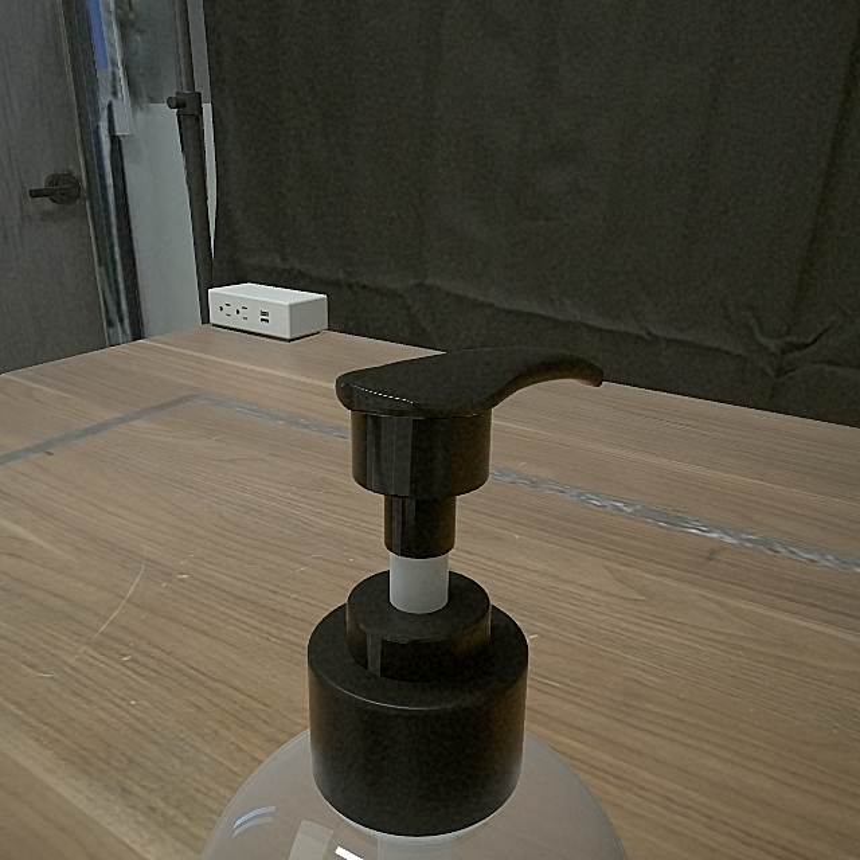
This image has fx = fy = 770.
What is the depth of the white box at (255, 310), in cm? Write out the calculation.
Real span ≈ 15.5 cm
Edges: (209, 303), (327, 322)
Span in the image = √((327 - 209)² + (322 - 303)²) = 120 px
Depth = focal length × real span / span in the image = 770 × 15.5 / 120 = 99.5 cm
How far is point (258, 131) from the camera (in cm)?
97.5
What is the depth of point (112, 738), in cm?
32.4
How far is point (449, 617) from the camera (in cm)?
9.9
